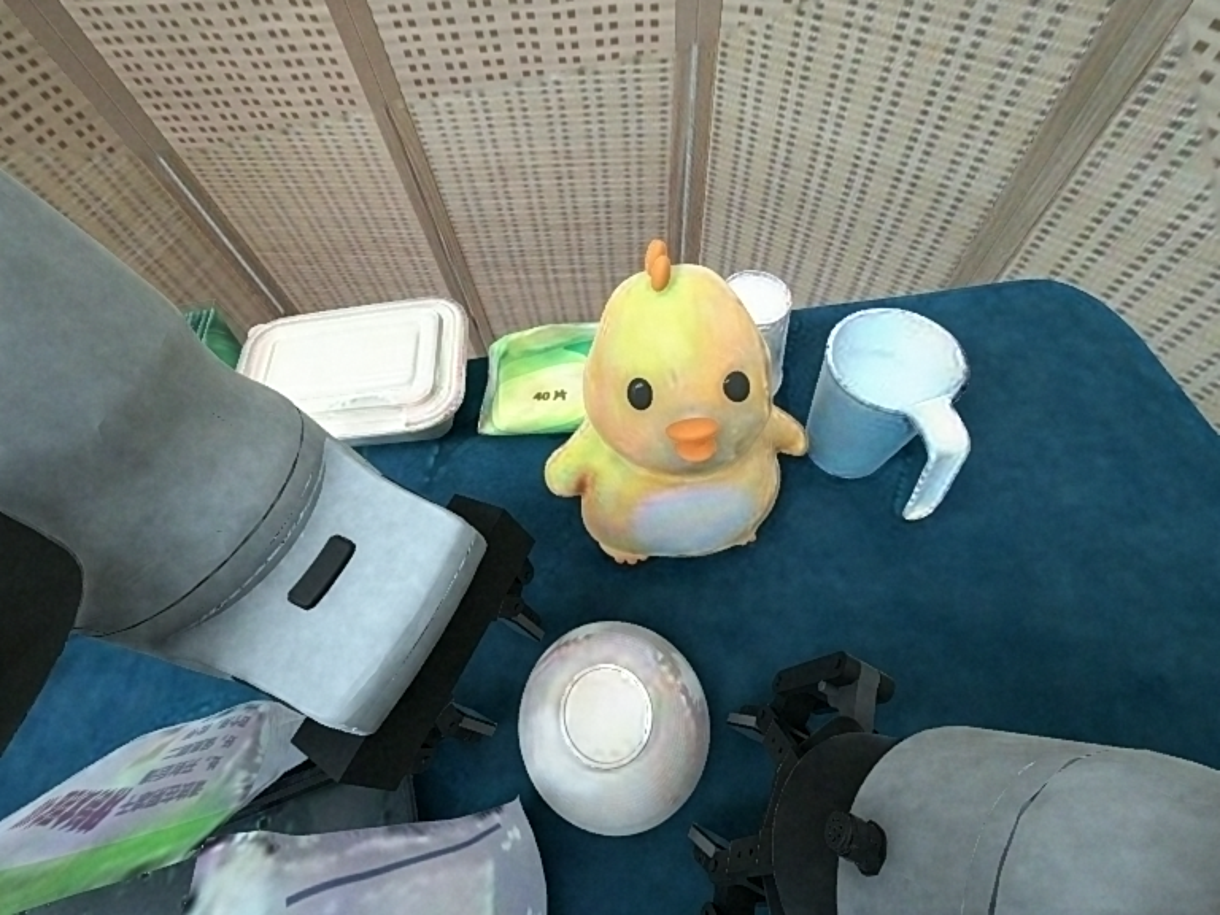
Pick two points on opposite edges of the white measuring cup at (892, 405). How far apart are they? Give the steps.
Physical size ≈ 11.4 cm
Edges: (852, 477), (938, 324)
Apparent size = sqrt((938 - 852)^2 + (477 - 324)^2) = 176 px
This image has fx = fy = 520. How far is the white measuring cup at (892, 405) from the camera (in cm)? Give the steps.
Depth = focal length * physical size / apparent size = 520 * 11.4 / 176 = 33.7 cm
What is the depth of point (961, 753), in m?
0.128
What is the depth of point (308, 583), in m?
0.147
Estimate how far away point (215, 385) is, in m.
0.146
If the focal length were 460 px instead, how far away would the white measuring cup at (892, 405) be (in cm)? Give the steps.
Depth = focal length * physical size / apparent size = 460 * 11.4 / 176 = 29.8 cm
